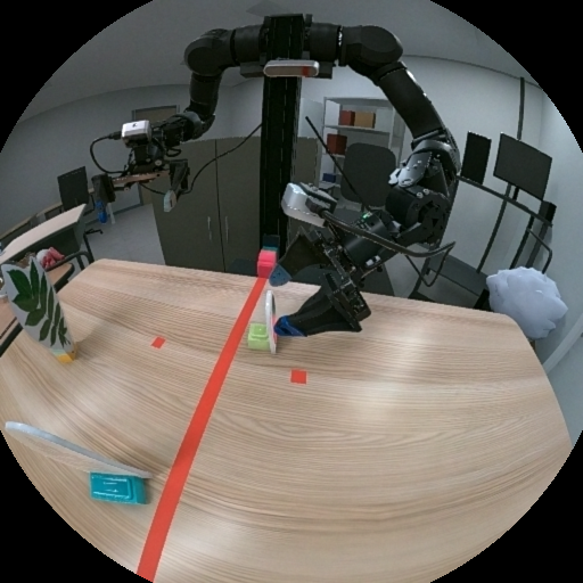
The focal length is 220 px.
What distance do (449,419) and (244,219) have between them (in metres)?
1.049

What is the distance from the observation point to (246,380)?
0.263 meters

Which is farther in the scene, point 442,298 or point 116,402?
point 442,298

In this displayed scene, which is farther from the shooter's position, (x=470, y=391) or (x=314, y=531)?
(x=470, y=391)

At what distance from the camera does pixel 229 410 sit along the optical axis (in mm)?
228

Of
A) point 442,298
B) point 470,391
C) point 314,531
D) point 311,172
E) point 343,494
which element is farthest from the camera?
point 442,298

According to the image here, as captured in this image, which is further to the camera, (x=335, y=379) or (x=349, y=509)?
(x=335, y=379)

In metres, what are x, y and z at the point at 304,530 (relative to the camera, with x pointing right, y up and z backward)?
(0.012, -0.225, -0.122)

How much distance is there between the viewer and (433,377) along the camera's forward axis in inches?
10.55

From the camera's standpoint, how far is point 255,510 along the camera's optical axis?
0.137 meters

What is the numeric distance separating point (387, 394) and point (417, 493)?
0.456ft

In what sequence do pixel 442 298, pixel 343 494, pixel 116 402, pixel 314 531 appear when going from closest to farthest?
1. pixel 314 531
2. pixel 343 494
3. pixel 116 402
4. pixel 442 298

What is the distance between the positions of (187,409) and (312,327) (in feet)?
0.590

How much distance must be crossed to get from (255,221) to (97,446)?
3.309 ft

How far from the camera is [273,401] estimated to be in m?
0.243

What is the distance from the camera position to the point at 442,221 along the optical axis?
0.187 metres

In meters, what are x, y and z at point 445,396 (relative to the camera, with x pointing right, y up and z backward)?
(0.221, -0.151, -0.239)

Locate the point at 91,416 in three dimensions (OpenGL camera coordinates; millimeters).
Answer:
(-265, -165, -175)

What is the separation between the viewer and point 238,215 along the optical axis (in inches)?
39.53

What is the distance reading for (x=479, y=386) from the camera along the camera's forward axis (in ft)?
0.799

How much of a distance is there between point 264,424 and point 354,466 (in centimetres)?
11.1

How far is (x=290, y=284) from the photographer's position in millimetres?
436

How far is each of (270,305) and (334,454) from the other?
184mm
